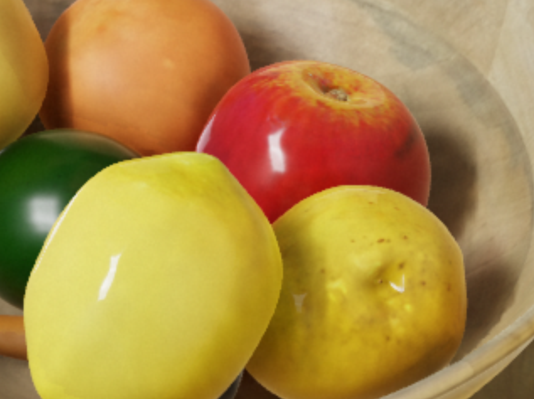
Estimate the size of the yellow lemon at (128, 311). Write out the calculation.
Physical size: about 8.2 cm
Opposite edges: (40, 396), (250, 195)
Size in pixels = sqrt((250 - 40)^2 + (396 - 195)^2) = 291 px
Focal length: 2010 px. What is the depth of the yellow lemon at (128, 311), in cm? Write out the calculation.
Depth = focal length * physical size / size in pixels = 2010 * 8.2 / 291 = 56.6 cm
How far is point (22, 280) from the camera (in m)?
0.661
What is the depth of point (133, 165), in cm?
56.3
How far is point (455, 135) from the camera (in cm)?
70.2
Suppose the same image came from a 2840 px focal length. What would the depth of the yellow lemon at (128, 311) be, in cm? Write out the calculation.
Depth = focal length * physical size / size in pixels = 2840 * 8.2 / 291 = 80.0 cm
